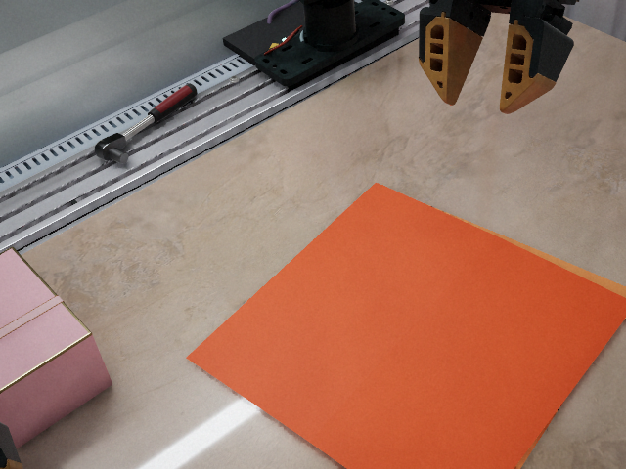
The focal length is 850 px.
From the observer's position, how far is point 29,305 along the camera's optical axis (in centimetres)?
70.0

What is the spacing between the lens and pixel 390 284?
2.525ft

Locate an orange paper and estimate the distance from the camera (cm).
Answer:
(455, 341), 71.6 cm

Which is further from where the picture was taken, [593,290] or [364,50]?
[364,50]

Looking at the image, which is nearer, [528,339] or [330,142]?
[528,339]

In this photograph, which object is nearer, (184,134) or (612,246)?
(612,246)

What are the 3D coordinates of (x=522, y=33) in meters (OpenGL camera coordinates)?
(0.141, 0.135, -0.569)

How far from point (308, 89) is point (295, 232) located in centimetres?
25.1

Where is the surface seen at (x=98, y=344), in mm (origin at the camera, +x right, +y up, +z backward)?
(-191, -98, -754)

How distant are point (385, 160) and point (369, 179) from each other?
0.035m

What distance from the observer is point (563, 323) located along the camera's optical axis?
2.367 feet

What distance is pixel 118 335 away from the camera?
759 millimetres

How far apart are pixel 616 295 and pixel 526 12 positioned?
0.972 feet

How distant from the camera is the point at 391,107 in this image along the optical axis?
0.975m

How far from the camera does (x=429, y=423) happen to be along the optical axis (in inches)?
26.01

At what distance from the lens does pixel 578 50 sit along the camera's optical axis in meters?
1.028

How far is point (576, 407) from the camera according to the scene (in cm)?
66.4

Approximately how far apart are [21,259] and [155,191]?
195 mm
